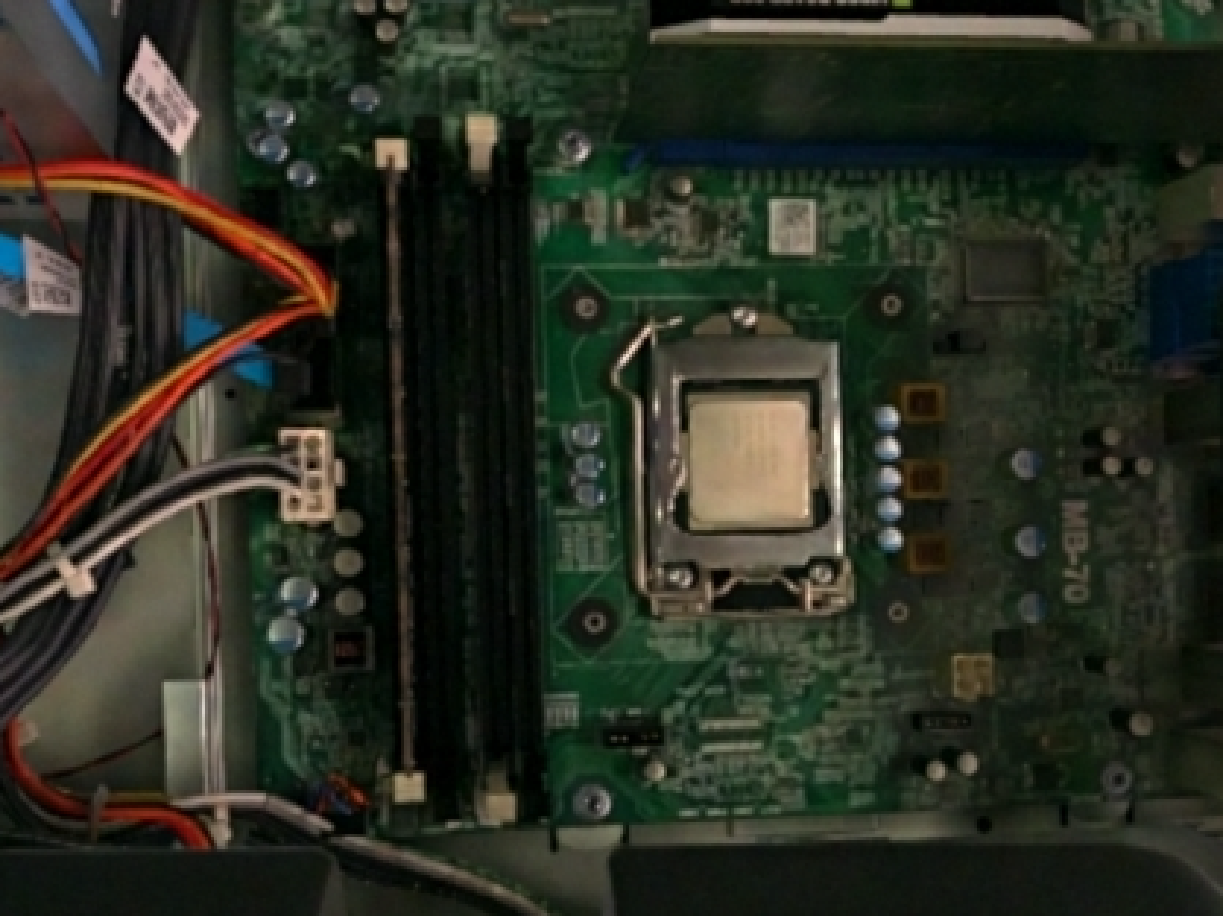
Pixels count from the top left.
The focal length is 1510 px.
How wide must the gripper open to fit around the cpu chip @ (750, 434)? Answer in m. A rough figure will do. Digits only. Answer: 0.03
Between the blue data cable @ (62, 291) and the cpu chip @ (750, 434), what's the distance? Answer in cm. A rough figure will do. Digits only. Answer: 16
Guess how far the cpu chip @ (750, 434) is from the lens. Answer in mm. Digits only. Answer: 359
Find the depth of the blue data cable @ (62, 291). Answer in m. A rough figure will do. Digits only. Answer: 0.31
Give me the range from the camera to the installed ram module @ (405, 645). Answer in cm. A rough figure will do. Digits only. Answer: 32
